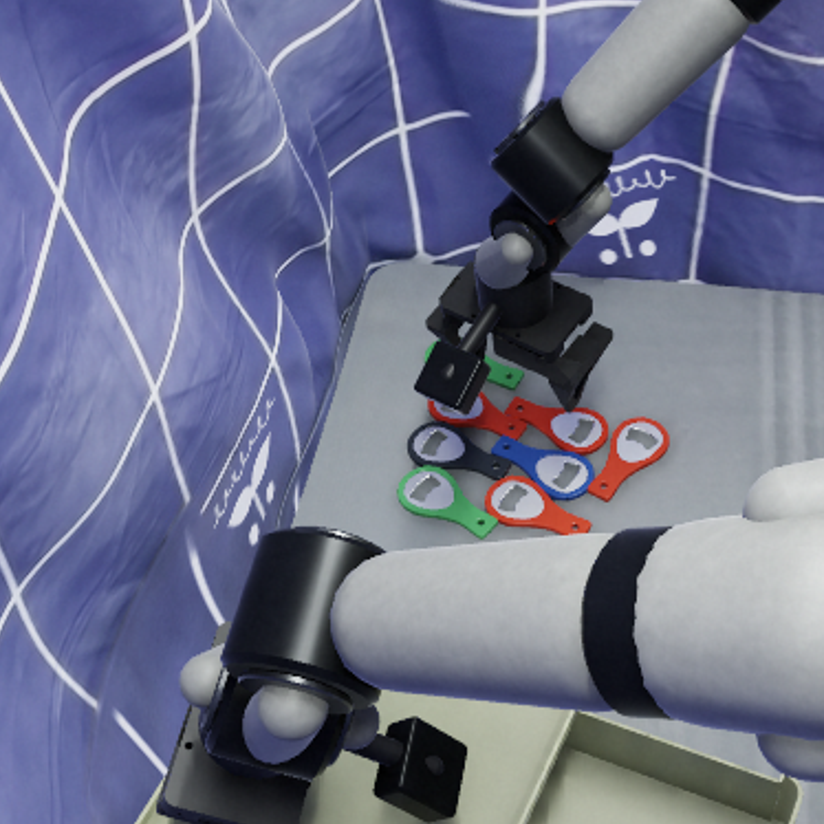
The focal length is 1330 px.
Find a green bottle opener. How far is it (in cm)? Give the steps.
Pixel: (439, 505)
Edge pixels: (401, 482), (493, 515)
Size in pixels = √((493 - 401)² + (515 - 482)²) = 98 px
True size ≈ 8.7 cm
Distance = focal length · true size / size in pixels = 1330 · 8.7 / 98 = 118.1 cm
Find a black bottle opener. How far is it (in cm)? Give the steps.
Pixel: (481, 461)
Edge pixels: (408, 439), (501, 456)
Size in pixels = √((501 - 408)² + (456 - 439)²) = 95 px
True size ≈ 8.5 cm
Distance = focal length · true size / size in pixels = 1330 · 8.5 / 95 = 119.0 cm
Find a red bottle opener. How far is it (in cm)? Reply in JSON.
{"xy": [615, 468], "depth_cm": 113.5}
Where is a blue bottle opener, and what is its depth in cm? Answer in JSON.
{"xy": [525, 459], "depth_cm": 114.3}
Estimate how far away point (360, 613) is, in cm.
48.6
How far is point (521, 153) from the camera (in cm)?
84.5
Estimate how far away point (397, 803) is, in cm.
67.6
